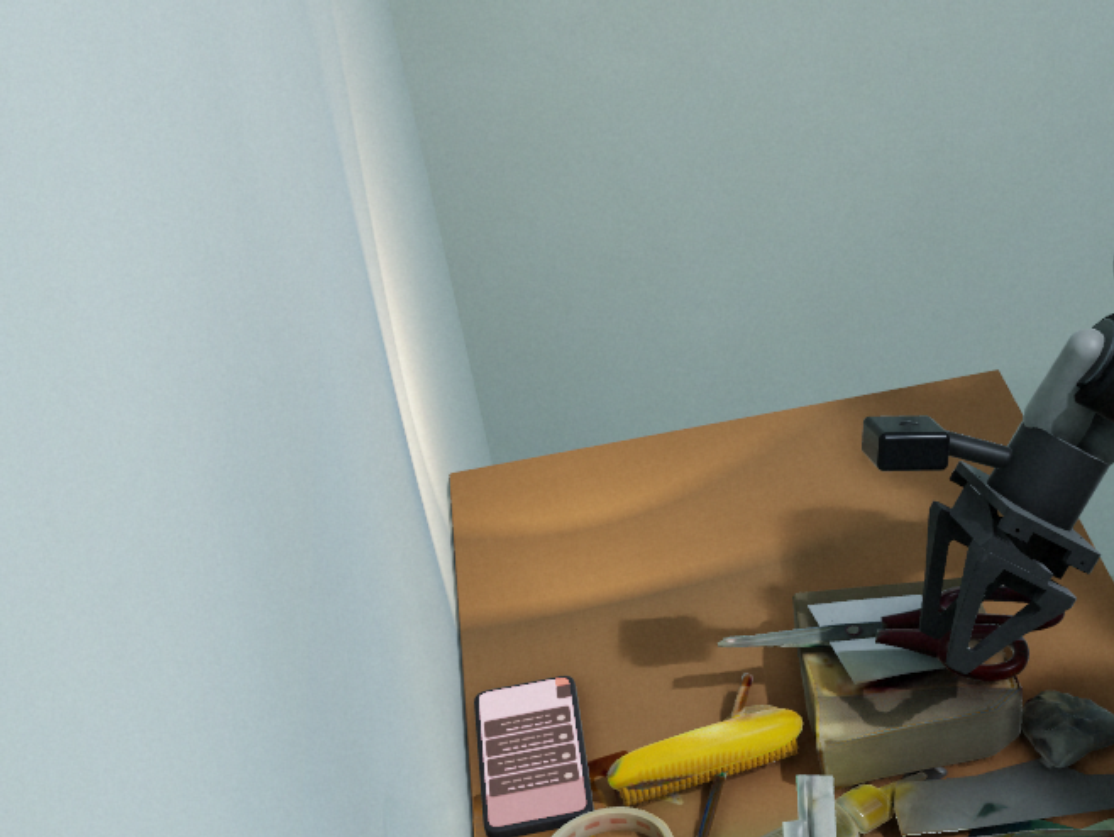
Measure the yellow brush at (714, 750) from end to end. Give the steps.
True size ≈ 12.7 cm
Edges: (609, 783), (802, 724)
Size in pixels = sqrt((802 - 609)^2 + (783 - 724)^2) = 202 px
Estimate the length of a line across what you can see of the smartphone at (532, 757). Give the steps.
True size ≈ 7.0 cm
Edges: (479, 765), (585, 750)
Size in pixels = sqrt((585 - 479)^2 + (765 - 750)^2) = 107 px
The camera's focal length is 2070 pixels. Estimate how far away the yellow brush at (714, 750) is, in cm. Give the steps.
Distance = focal length * true size / size in pixels = 2070 * 12.7 / 202 = 130.1 cm
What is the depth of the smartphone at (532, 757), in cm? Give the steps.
Distance = focal length * true size / size in pixels = 2070 * 7.0 / 107 = 135.4 cm
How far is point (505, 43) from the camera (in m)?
2.165
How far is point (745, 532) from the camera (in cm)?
154.1
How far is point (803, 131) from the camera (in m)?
2.257
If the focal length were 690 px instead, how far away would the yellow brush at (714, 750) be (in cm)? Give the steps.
Distance = focal length * true size / size in pixels = 690 * 12.7 / 202 = 43.4 cm
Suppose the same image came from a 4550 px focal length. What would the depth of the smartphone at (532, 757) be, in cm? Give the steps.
Distance = focal length * true size / size in pixels = 4550 * 7.0 / 107 = 297.7 cm
